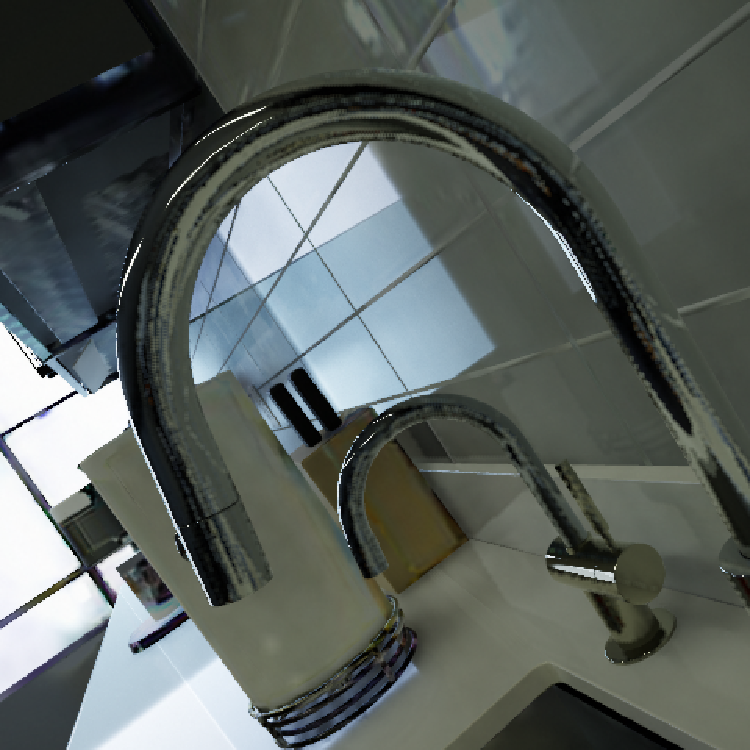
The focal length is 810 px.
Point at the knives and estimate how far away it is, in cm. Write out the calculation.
Pixel: (278, 391)
Edges: (272, 385), (316, 445)
Apparent span = √((316 − 272)² + (445 − 385)²) = 74 px
Physical span ≈ 8.8 cm
Distance from the camera = focal length × physical span / apparent span = 810 × 8.8 / 74 = 96.3 cm
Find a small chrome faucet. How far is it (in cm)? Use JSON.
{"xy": [607, 569], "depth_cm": 50.9}
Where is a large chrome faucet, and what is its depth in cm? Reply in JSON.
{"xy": [719, 458], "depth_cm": 33.9}
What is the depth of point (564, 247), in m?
0.34
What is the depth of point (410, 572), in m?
0.97
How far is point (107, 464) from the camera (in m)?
0.69
